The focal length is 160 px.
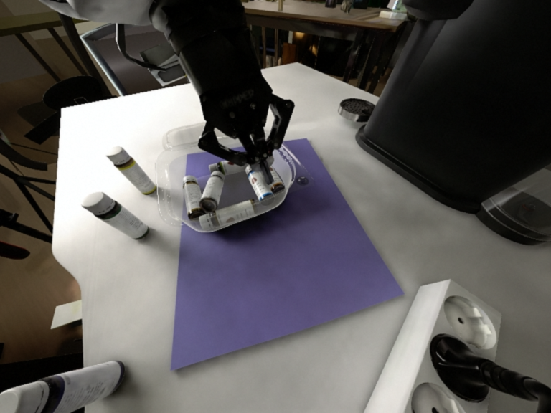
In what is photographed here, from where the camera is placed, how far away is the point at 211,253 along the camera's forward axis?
0.216 meters

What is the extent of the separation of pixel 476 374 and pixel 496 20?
1.096 ft

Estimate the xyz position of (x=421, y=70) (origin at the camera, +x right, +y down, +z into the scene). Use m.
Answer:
(0.213, -0.198, 0.239)

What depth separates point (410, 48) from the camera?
0.244 metres

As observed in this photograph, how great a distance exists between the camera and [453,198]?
0.266m

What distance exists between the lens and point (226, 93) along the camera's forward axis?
0.173 m

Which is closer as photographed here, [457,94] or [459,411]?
[459,411]

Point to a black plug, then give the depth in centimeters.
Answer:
(478, 371), 11.1 centimeters

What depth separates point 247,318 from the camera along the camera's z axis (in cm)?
17.6

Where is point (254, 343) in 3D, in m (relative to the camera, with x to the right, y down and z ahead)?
(-0.021, 0.137, 0.164)

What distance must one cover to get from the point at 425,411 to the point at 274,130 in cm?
30.6

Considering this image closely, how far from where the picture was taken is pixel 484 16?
180 millimetres

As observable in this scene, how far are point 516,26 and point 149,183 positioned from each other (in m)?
0.480

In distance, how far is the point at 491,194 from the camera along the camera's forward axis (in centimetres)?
24.4

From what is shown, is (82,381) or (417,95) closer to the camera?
(82,381)

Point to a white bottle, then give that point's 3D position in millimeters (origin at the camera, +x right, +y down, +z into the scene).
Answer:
[68,388], at (-138, 121, 110)

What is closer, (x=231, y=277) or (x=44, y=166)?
(x=231, y=277)

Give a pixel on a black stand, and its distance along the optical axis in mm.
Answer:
[6, 171], 588 mm

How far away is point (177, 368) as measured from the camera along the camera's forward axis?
0.152m

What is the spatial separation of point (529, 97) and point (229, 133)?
1.079 ft
